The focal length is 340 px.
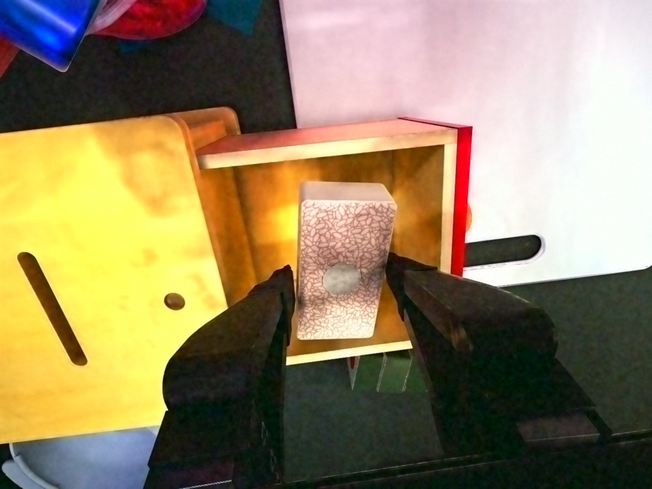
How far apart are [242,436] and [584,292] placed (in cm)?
32.9

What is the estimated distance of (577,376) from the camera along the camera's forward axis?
1.085 feet

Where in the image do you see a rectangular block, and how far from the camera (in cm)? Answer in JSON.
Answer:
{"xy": [340, 307], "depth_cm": 14.9}

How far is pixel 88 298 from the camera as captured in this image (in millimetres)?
145

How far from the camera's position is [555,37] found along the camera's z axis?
0.21 metres

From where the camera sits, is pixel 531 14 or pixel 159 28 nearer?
pixel 159 28

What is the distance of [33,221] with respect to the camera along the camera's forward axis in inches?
5.15

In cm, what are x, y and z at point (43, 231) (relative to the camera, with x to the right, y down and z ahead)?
(-11.2, -0.5, 13.3)

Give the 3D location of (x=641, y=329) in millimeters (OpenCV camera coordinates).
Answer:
(292, 78, 310)

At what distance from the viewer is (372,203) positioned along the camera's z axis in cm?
12.4

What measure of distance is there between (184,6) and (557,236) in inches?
11.30

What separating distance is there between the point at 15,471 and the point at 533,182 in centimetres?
45.9

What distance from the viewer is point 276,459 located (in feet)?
0.31

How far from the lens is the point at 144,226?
0.13 m

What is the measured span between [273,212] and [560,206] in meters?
0.21

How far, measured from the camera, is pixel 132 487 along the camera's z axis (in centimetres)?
29.6

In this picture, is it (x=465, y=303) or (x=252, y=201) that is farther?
(x=252, y=201)

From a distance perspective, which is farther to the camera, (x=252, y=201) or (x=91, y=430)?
(x=252, y=201)
